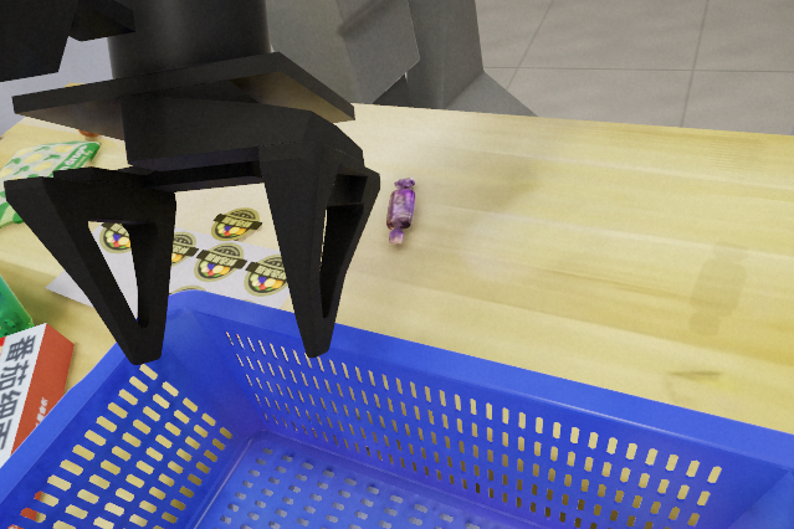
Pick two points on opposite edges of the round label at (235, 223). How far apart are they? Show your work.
Physical size ≈ 4.8 cm
Edge pixels: (211, 231), (259, 216)
Size in pixels = √((259 − 211)² + (231 − 216)²) = 50 px
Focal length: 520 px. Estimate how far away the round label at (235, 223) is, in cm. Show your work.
Distance = focal length × physical size ÷ size in pixels = 520 × 4.8 ÷ 50 = 49.9 cm
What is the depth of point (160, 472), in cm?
30.2
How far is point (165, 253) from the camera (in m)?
0.236
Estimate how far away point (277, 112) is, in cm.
16.7
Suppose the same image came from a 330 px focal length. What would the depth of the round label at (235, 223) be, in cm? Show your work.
Distance = focal length × physical size ÷ size in pixels = 330 × 4.8 ÷ 50 = 31.7 cm
